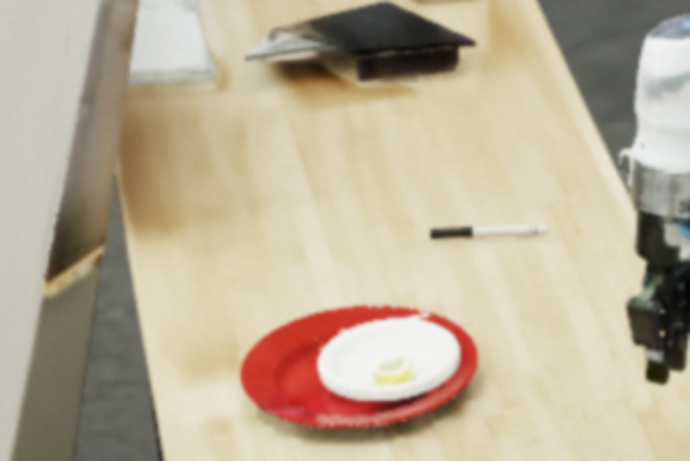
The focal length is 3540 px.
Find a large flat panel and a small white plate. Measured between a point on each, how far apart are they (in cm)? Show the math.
Large flat panel: at (79, 15), depth ≈ 420.9 cm
Small white plate: at (436, 348), depth ≈ 386.5 cm
Difference in the image plane ≈ 56.5 cm
Depth difference = 420.9 - 386.5 = 34.4 cm
Total distance = sqrt(difference in the image plane^2 + depth difference^2) = sqrt(56.5^2 + 34.4^2) = 66.1 cm
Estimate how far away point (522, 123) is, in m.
4.376
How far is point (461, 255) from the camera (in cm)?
409.2
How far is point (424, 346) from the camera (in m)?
3.877
